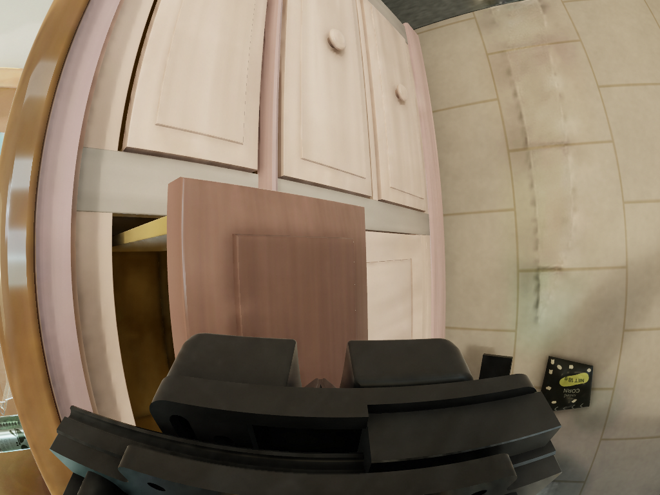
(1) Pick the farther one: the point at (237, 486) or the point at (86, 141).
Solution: point at (86, 141)
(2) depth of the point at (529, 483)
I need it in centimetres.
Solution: 2.8
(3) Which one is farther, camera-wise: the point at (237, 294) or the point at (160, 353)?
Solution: point at (160, 353)
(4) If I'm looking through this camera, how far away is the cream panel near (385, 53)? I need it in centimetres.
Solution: 60.4
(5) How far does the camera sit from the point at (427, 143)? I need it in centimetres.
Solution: 76.5
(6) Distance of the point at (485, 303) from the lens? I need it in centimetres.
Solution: 75.3
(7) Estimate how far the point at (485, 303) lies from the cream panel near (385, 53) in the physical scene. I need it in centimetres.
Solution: 67.8
